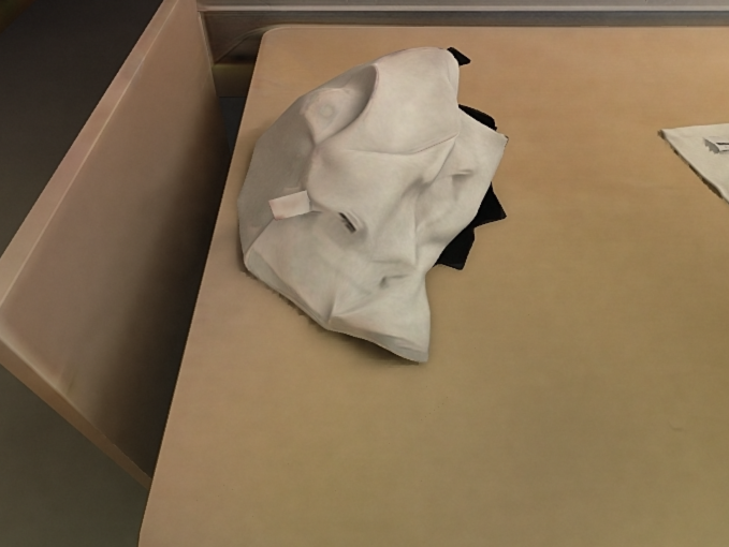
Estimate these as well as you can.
In the comparison between the spot at (646, 210) and the spot at (516, 395), the closer to the camera is the spot at (516, 395).
In the comparison between the spot at (404, 4) and the spot at (629, 542), the closer to the camera is the spot at (629, 542).
In the comparison between the spot at (520, 208) and the spot at (231, 432), the closer to the camera is the spot at (231, 432).
Measured from the camera, the spot at (676, 472) is 16.8 in away.
